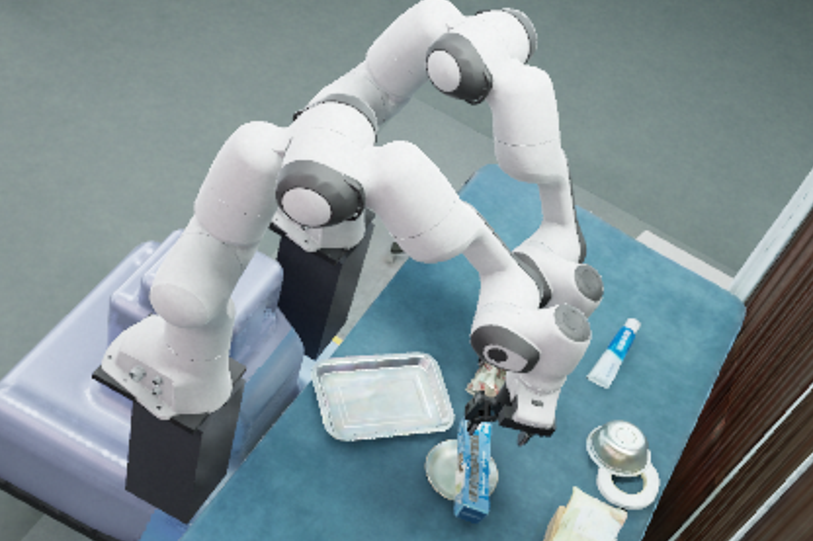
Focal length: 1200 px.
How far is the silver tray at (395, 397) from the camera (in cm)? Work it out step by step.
Physical size ~ 24.5 cm
Opposite edges: (319, 401), (445, 389)
Apparent size = sqrt((445 - 319)**2 + (401 - 389)**2) = 127 px
Distance = focal length * physical size / apparent size = 1200 * 24.5 / 127 = 231.5 cm
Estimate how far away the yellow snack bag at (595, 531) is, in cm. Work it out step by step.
Physical size ~ 10.6 cm
Opposite edges: (561, 517), (615, 540)
Apparent size = sqrt((615 - 561)**2 + (540 - 517)**2) = 59 px
Distance = focal length * physical size / apparent size = 1200 * 10.6 / 59 = 215.6 cm
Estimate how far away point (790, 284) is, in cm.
248.3
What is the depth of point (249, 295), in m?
2.258
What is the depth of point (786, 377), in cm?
234.8
